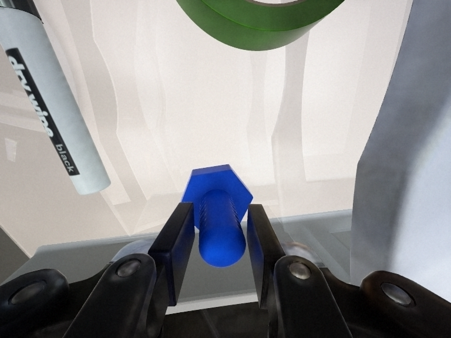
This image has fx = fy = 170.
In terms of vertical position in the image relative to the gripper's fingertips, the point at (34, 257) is further down.
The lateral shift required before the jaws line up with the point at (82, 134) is 3 in left.
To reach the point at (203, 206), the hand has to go left.
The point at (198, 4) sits 4 in from the gripper's fingertips.
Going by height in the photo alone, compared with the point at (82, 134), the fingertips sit lower.
